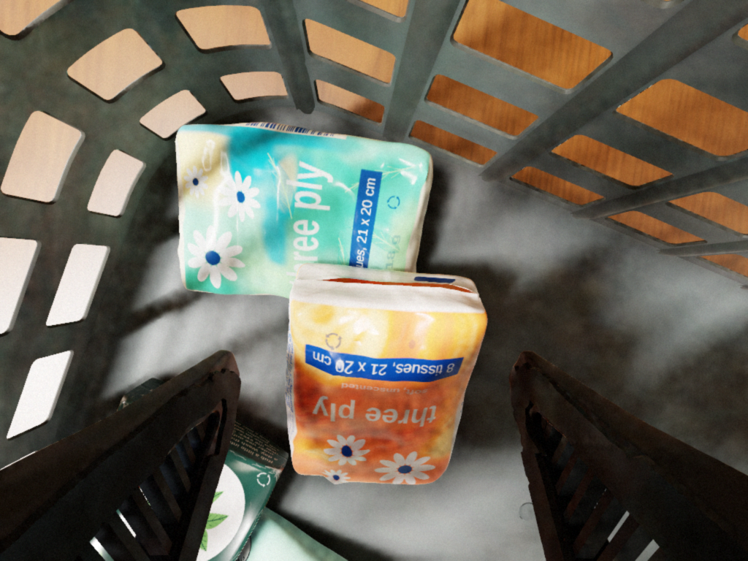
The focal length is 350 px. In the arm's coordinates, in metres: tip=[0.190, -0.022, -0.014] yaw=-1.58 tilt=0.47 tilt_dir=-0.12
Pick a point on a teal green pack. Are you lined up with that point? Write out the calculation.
Teal green pack: at (331, 201)
Where the gripper would land: (370, 349)
Offset right in the picture ≈ -0.012 m
Offset up in the picture ≈ 0.047 m
Picture right, in the arm's axes = (cos(yaw), sin(yaw)) = (cos(-1.58), sin(-1.58)) = (-0.009, -1.000)
Picture up, in the arm's axes = (-sin(yaw), cos(yaw)) = (1.000, -0.009)
Move = offset right × picture right + offset up × picture up = -0.012 × (-0.009, -1.000) + 0.047 × (1.000, -0.009) = (0.047, 0.012) m
Goal = tip + move = (0.190, -0.022) + (0.047, 0.012) = (0.237, -0.010) m
Length of the move = √(0.047² + 0.012²) = 0.049 m
Lined up (within 0.02 m)? 0.049 ≥ 0.02, so no
